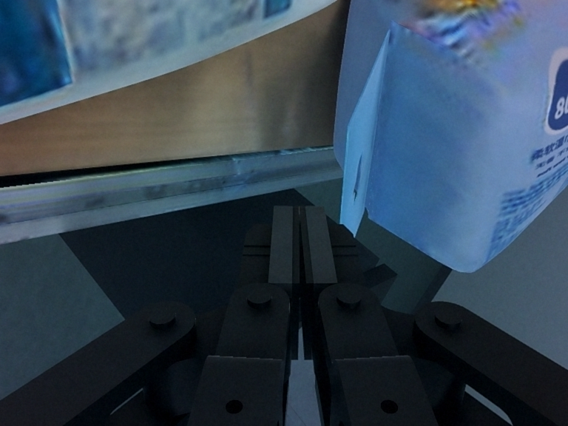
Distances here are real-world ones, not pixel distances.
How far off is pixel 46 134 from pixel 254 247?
0.078m

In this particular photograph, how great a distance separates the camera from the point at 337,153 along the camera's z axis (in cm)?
27.3

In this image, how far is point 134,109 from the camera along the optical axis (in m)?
0.177

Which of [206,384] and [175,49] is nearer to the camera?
[206,384]

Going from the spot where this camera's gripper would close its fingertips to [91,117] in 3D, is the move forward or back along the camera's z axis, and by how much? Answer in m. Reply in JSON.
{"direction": "forward", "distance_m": 0.025}

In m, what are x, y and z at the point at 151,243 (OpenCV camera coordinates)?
(-0.110, 0.025, 0.437)

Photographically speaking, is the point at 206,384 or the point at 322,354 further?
the point at 322,354

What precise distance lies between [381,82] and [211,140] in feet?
0.233

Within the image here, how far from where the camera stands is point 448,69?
0.595 ft

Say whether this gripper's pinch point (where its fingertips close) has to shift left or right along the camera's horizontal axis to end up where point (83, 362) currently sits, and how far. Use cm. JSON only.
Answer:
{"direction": "left", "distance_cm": 3.8}

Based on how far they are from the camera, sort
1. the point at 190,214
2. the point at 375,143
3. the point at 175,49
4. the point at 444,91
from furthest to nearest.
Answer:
the point at 190,214 → the point at 375,143 → the point at 444,91 → the point at 175,49

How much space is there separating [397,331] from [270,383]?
0.035 meters

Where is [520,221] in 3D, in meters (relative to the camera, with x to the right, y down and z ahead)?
(0.101, 0.004, 0.226)

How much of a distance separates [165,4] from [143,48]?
0.012 m

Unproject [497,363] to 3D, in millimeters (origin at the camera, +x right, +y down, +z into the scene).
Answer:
(36, 26, 90)

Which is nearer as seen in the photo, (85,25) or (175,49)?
(85,25)

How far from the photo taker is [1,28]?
0.100 m

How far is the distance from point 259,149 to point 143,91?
7.4cm

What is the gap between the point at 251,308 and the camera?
10.2cm

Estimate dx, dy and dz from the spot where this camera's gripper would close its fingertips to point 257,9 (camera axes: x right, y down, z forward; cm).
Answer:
(-1.1, -6.5, 0.1)

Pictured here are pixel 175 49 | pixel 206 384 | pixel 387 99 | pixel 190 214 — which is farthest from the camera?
pixel 190 214

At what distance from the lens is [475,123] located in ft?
0.612

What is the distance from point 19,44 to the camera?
10.5cm

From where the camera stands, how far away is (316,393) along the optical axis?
4.44 inches

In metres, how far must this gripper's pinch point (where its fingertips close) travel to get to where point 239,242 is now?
0.261

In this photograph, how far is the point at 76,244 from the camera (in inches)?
20.67

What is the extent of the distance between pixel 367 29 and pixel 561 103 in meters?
0.077
